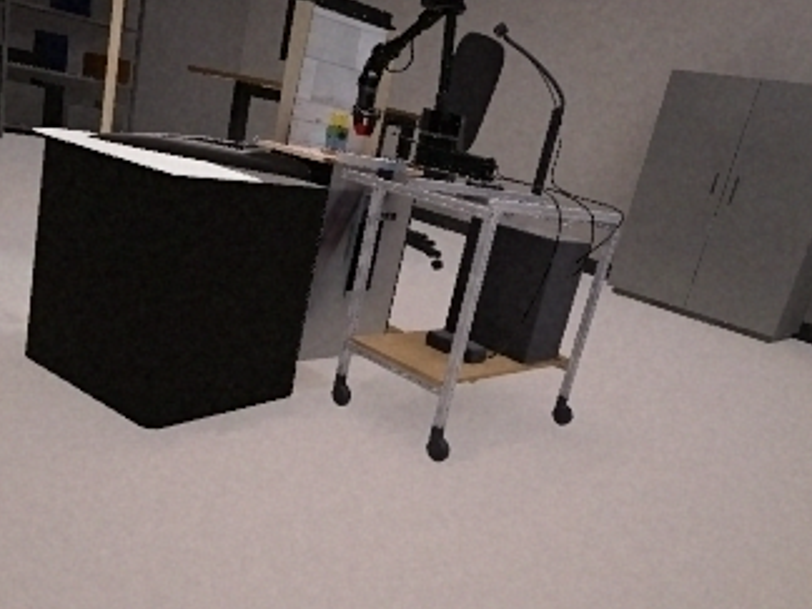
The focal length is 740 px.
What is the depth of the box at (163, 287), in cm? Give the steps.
True span ≈ 58.3 cm
Edge pixels: (33, 265), (305, 312)
Span in the image = √((305 − 33)² + (312 − 265)²) = 276 px
Depth = focal length × true span / span in the image = 740 × 58.3 / 276 = 156.3 cm
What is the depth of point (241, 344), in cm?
154.6
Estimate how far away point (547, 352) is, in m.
1.814
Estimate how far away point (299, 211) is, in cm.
154.6
